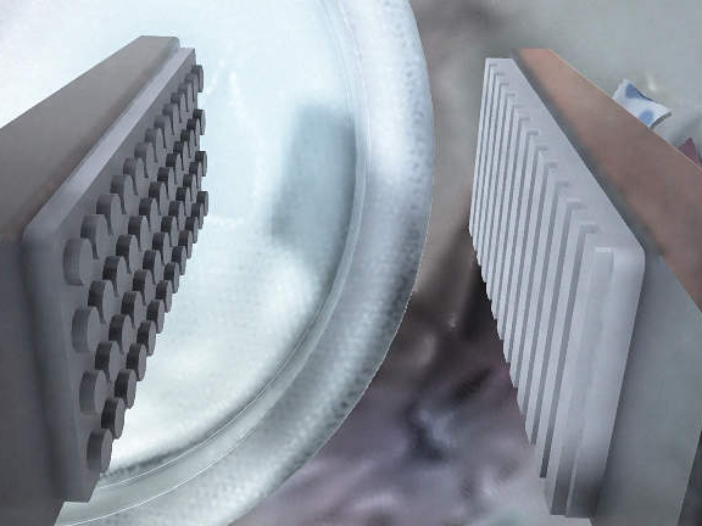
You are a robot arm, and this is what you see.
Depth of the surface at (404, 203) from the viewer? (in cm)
13
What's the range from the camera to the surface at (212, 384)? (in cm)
14
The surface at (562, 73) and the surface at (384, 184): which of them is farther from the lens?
surface at (384, 184)
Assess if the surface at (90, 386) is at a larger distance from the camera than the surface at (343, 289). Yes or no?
no
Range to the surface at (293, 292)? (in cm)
14
